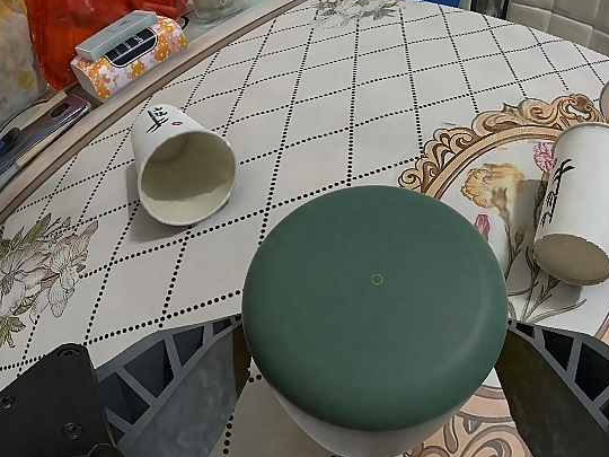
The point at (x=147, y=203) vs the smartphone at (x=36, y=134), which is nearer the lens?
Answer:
The point at (x=147, y=203)
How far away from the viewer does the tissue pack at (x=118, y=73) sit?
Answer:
412 mm
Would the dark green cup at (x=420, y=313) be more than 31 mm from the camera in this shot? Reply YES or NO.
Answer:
YES
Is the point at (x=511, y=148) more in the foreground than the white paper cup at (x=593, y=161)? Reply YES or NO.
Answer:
NO
